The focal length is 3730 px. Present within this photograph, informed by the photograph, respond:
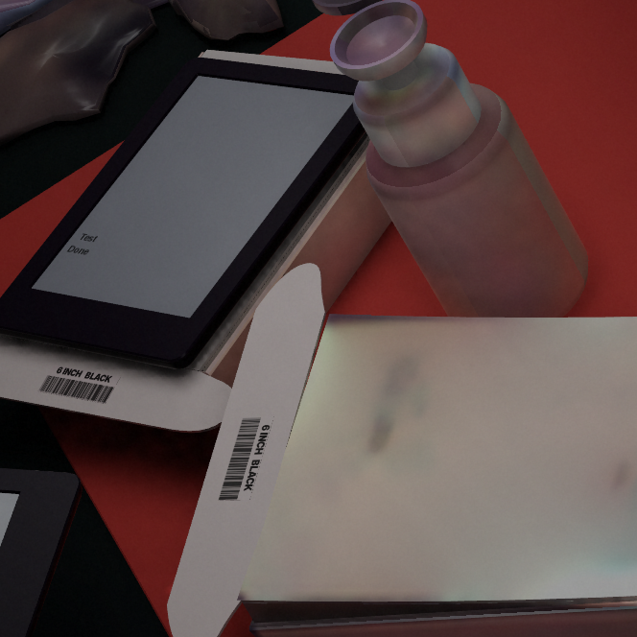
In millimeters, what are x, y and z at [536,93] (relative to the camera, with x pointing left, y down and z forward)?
(-90, -93, 1544)

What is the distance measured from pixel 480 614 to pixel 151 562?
192mm

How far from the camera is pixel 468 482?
1.33m

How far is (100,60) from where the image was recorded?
169.5 centimetres

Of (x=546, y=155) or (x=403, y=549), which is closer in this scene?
(x=403, y=549)

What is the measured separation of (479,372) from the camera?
4.473 feet

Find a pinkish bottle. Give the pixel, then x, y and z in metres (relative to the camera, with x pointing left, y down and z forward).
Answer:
[512, 267], at (-0.073, -0.019, 1.411)

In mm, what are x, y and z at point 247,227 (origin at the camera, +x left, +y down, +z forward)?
(28, -36, 1491)

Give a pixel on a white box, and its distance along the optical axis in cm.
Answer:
[449, 500], 132.7 cm

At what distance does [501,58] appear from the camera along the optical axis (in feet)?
5.16

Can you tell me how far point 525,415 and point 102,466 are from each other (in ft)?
0.73

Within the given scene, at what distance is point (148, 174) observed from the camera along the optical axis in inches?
60.93

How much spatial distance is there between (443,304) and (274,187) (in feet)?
0.34

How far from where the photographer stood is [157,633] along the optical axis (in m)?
1.41

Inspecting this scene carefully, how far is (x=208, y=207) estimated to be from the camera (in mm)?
1513

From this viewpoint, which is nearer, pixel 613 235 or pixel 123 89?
pixel 613 235

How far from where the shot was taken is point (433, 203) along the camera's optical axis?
138.8 centimetres

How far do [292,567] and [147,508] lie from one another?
145mm

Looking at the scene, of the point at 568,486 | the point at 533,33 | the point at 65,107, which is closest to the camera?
the point at 568,486
